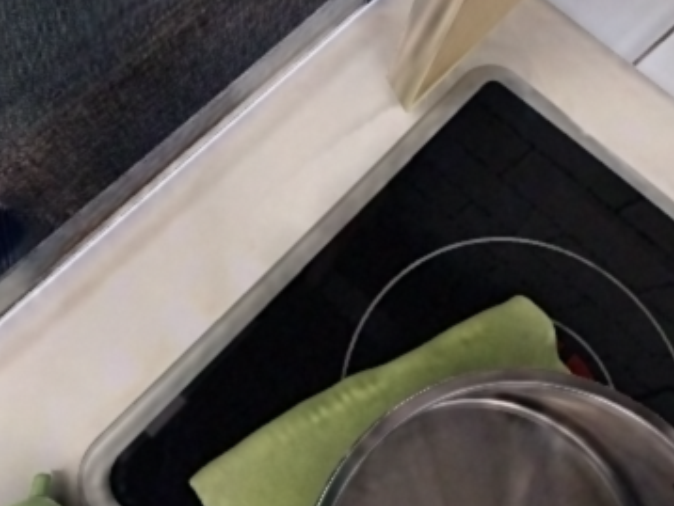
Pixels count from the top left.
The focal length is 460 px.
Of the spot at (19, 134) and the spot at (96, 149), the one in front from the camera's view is the spot at (19, 134).
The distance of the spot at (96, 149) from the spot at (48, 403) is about 10 inches.
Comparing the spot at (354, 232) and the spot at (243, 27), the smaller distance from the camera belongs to the spot at (354, 232).
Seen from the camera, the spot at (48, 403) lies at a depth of 5 inches.
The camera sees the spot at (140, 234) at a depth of 5 inches.
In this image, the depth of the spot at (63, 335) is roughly 5 inches.
